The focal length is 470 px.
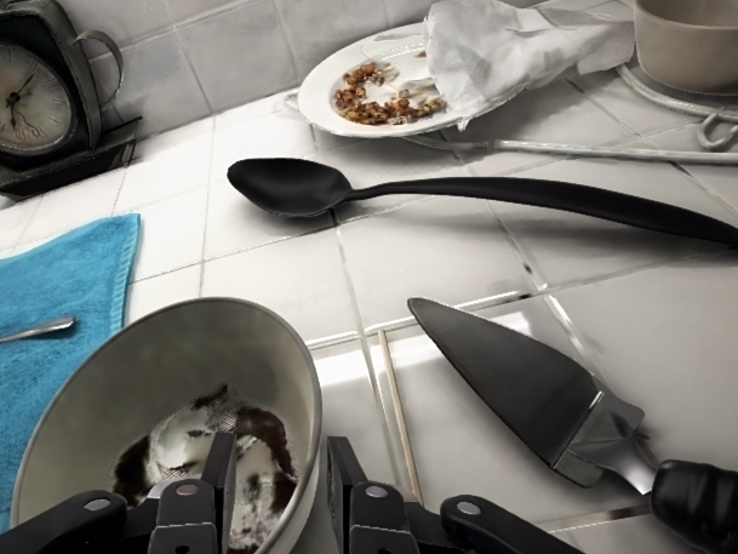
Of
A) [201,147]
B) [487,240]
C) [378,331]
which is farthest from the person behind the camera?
[201,147]

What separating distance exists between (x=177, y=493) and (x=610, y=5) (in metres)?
0.594

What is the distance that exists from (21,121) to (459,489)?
54.8 centimetres

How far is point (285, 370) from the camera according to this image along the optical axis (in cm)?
24.9

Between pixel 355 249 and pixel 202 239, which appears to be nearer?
pixel 355 249

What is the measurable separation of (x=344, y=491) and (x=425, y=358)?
0.165 m

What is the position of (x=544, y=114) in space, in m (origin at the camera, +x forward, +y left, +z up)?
(0.415, -0.137, 0.135)

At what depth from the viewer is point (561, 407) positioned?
0.242 metres

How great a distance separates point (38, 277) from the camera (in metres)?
0.391

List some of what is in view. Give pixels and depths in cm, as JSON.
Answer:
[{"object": "white paper napkin", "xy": [470, 75], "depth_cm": 38.8}, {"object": "black serving spoon", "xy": [275, 194], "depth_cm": 39.5}, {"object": "thin wooden chopstick", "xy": [417, 486], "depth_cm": 23.6}]

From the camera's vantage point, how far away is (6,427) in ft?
0.935

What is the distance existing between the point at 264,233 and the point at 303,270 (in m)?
0.060

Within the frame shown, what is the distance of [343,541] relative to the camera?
0.122 m

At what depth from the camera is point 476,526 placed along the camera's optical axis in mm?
106

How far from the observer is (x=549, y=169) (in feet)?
1.214

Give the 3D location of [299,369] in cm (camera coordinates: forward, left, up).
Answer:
(22.5, 3.5, -4.3)

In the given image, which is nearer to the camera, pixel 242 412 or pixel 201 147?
pixel 242 412

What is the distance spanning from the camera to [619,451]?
0.231 meters
